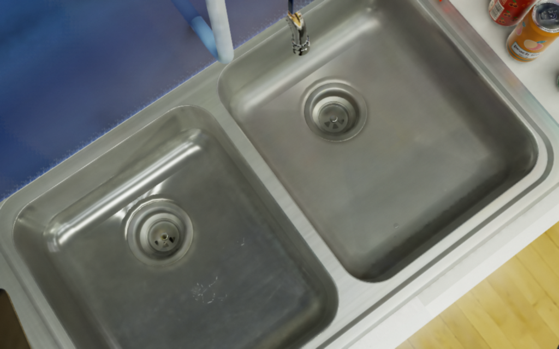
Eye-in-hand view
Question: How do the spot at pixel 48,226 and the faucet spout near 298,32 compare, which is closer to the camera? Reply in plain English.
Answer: Of the spot at pixel 48,226 and the faucet spout near 298,32, the lower depth value goes to the faucet spout near 298,32.

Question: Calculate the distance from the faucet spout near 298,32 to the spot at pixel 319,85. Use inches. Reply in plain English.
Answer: The estimated distance from the spot at pixel 319,85 to the faucet spout near 298,32 is 15.7 inches.

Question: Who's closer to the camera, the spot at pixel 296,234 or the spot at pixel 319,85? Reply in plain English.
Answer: Of the two, the spot at pixel 296,234 and the spot at pixel 319,85, the one nearest the camera is the spot at pixel 296,234.

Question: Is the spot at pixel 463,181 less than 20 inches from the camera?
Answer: No

